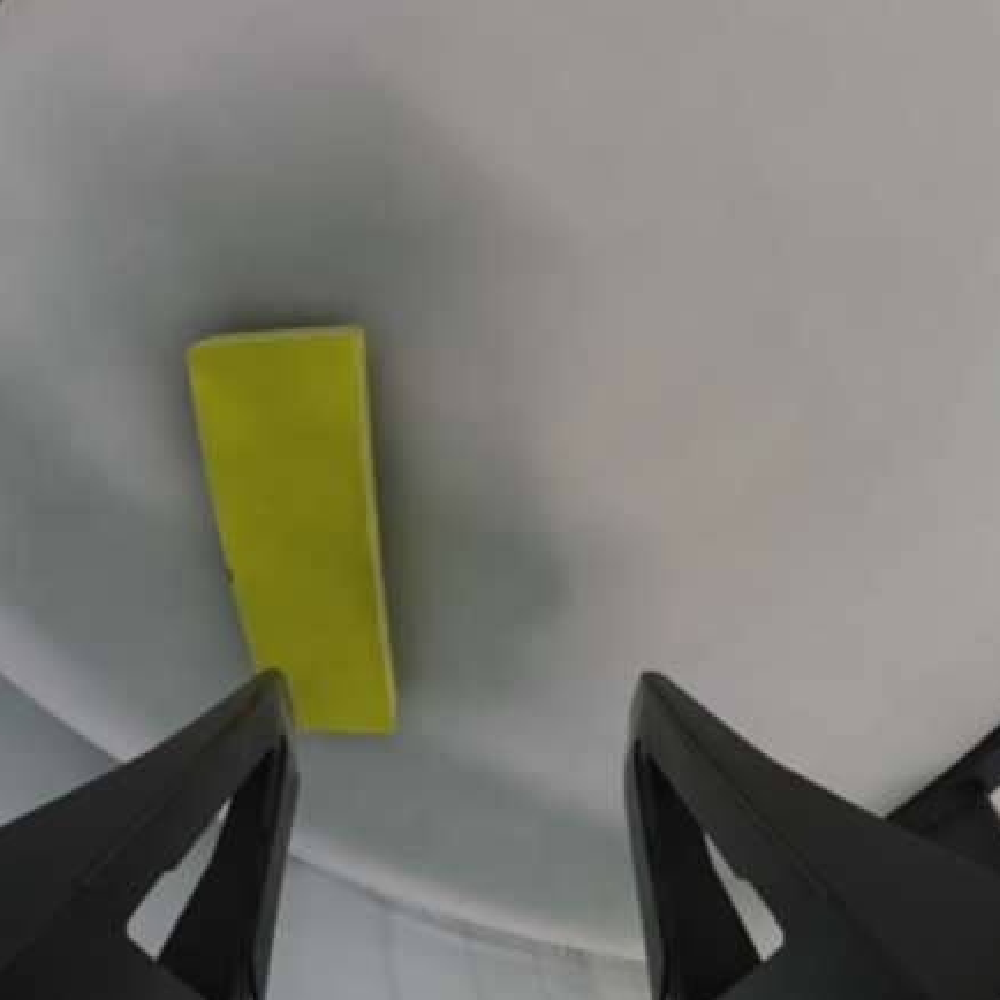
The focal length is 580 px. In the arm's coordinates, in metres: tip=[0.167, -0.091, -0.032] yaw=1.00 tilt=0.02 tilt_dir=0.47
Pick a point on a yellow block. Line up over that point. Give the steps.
Yellow block: pixel (266, 418)
Where the gripper would land: (456, 586)
Offset right in the picture: about -0.034 m
Offset up in the picture: about 0.045 m
Picture right, in the arm's axes = (cos(yaw), sin(yaw)) = (cos(1.00), sin(1.00)) = (0.540, 0.841)
Picture up, in the arm's axes = (-sin(yaw), cos(yaw)) = (-0.841, 0.540)
Move = offset right * picture right + offset up * picture up = -0.034 * (0.540, 0.841) + 0.045 * (-0.841, 0.540) = (-0.056, -0.004) m
New position = tip + move = (0.167, -0.091) + (-0.056, -0.004) = (0.111, -0.095) m
Distance to move = sqrt((-0.056)^2 + (-0.004)^2) = 0.056 m
Lined up before moving (within 0.02 m)? 0.056 >= 0.02, so no
